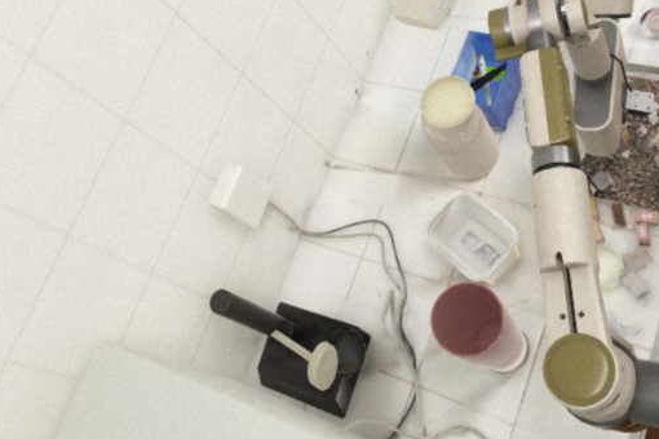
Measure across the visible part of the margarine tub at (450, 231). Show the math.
True span ≈ 13.7 cm
Edge pixels: (440, 207), (510, 268)
Span in the image = sqrt((510 - 440)^2 + (268 - 207)^2) = 93 px
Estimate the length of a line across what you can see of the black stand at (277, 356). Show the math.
True span ≈ 14.2 cm
Edge pixels: (266, 387), (297, 306)
Span in the image = sqrt((297 - 266)^2 + (387 - 306)^2) = 87 px
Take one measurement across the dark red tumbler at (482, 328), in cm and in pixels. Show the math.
True span ≈ 8.8 cm
Edge pixels: (455, 356), (505, 306)
Span in the image = sqrt((505 - 455)^2 + (356 - 306)^2) = 71 px
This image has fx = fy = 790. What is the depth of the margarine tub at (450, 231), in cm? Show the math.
Depth = focal length * true span / span in the image = 790 * 13.7 / 93 = 116.4 cm
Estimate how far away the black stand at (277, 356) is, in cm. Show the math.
Depth = focal length * true span / span in the image = 790 * 14.2 / 87 = 128.9 cm
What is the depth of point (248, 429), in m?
0.855
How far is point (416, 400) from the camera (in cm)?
116.9
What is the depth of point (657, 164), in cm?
114.6
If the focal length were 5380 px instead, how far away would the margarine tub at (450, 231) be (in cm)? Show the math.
Depth = focal length * true span / span in the image = 5380 * 13.7 / 93 = 792.5 cm
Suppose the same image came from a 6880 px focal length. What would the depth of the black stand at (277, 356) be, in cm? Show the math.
Depth = focal length * true span / span in the image = 6880 * 14.2 / 87 = 1122.9 cm
